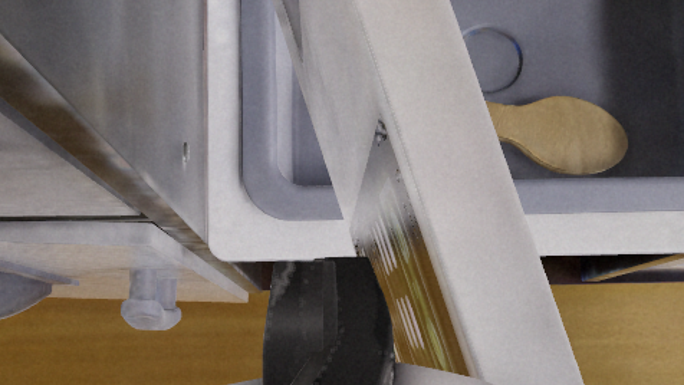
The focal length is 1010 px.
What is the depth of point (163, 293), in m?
0.574
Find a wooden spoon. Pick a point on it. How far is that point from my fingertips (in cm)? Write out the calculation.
Where the fingertips would meet: at (326, 347), depth ≈ 11.6 cm
Wooden spoon: at (595, 142), depth ≈ 52.5 cm
Forward = object depth - fingertip depth = 52.5 - 11.6 = 40.9 cm
Right of the fingertips ≈ 13.9 cm
Down from the fingertips ≈ -5.0 cm
Distance = √(forward² + right² + down²) = √(40.9² + 13.9² + (-5.0)²) = 43.5 cm
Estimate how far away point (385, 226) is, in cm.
14.4
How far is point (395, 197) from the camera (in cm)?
12.0
